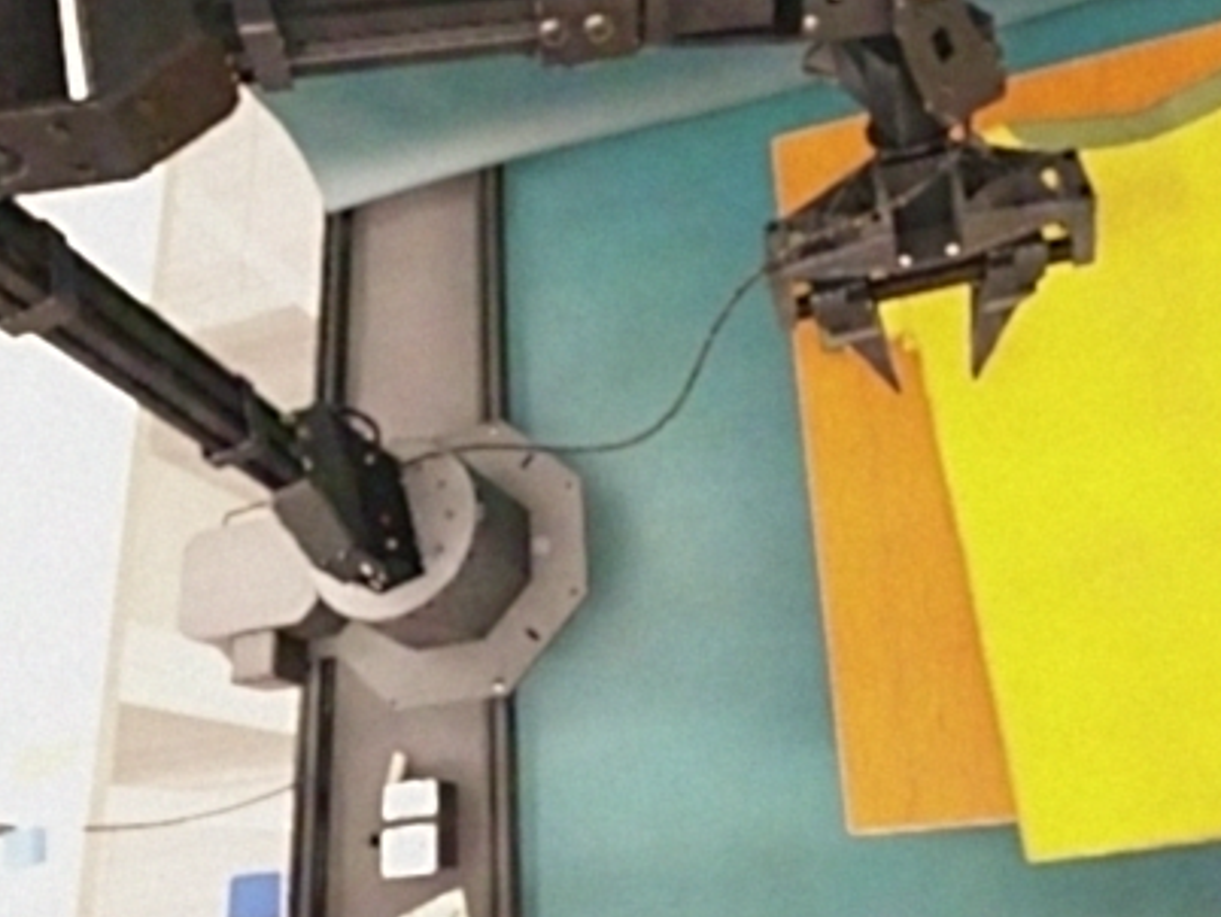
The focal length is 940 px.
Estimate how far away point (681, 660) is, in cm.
64.5
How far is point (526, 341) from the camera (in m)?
0.760
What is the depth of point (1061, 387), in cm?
51.8
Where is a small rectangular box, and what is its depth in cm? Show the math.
Position in the image: (423, 833)
Opposite edges: (419, 780), (419, 874)
Apparent size = 874 - 780 = 94 px
Physical size ≈ 6.1 cm
Depth = focal length * physical size / apparent size = 940 * 6.1 / 94 = 61.0 cm
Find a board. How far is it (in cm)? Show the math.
Position in the image: (885, 696)
Opposite edges: (823, 580), (965, 563)
Apparent size = sqrt((965 - 823)^2 + (580 - 563)^2) = 143 px
Physical size ≈ 7.7 cm
Depth = focal length * physical size / apparent size = 940 * 7.7 / 143 = 50.6 cm
